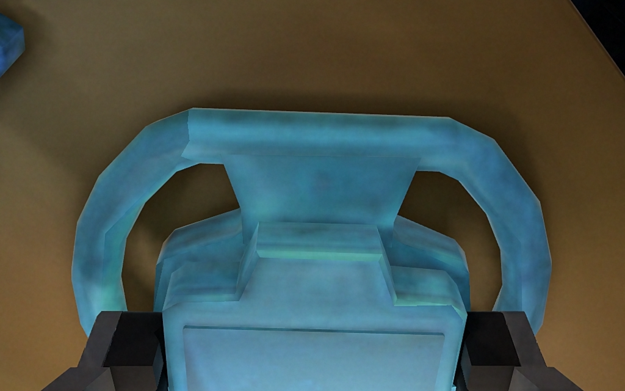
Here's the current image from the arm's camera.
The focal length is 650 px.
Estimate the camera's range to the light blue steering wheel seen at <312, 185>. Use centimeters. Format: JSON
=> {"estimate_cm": 12.7}
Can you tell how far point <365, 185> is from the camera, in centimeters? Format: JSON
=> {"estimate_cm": 12.7}
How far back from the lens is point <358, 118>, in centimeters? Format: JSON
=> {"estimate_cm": 12.7}
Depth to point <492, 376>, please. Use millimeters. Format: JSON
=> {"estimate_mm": 127}
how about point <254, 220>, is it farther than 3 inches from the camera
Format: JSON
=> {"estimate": true}
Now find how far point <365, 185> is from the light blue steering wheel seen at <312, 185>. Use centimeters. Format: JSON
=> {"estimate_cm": 1.0}
